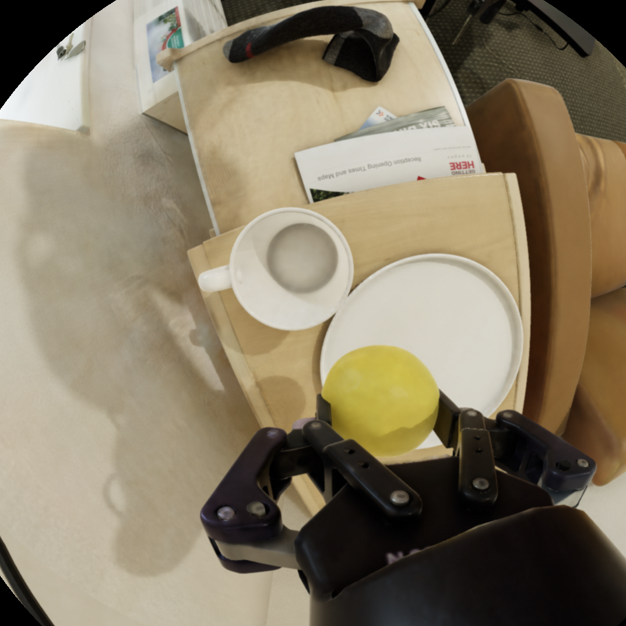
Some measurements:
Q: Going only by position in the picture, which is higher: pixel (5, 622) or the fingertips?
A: the fingertips
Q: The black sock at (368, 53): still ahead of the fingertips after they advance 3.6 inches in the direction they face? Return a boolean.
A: true
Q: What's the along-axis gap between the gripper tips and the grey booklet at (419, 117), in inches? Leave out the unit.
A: 5.5
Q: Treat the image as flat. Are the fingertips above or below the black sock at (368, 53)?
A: below
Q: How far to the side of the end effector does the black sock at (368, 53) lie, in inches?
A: right: 0.7
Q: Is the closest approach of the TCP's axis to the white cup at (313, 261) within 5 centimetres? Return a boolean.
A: false
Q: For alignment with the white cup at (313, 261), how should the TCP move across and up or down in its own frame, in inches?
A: left: 1.8, up: 3.6
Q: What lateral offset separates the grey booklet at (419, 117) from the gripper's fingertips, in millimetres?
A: right: 79
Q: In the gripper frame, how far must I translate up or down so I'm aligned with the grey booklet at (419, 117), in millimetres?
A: up: 281
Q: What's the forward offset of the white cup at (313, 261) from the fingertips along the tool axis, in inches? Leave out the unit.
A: 5.5
